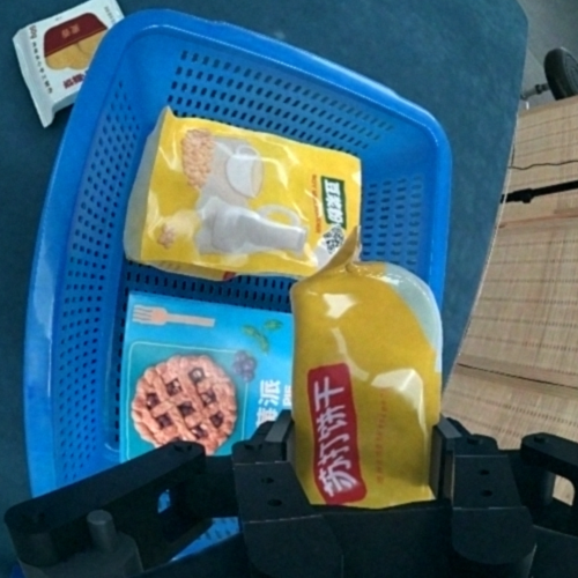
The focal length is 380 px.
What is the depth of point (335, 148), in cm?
32.0
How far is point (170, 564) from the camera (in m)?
0.041
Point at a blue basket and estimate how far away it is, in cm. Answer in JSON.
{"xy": [153, 53], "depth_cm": 20.1}
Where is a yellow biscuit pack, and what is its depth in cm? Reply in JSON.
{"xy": [353, 384], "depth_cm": 11.0}
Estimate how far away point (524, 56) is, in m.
0.586
